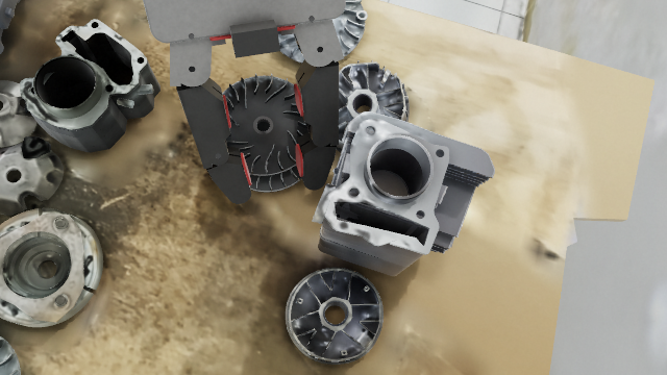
1. From where this photo was taken, how far away is the dull ramp plate at (35, 150)? Answer in mm.
668 millimetres
2. Say the depth of the spot at pixel (398, 143). Answer in mm.
525 millimetres
3. what's the real distance the worn cylinder block at (103, 89) to the worn clutch assembly at (28, 250)
Answer in mm.
192 millimetres
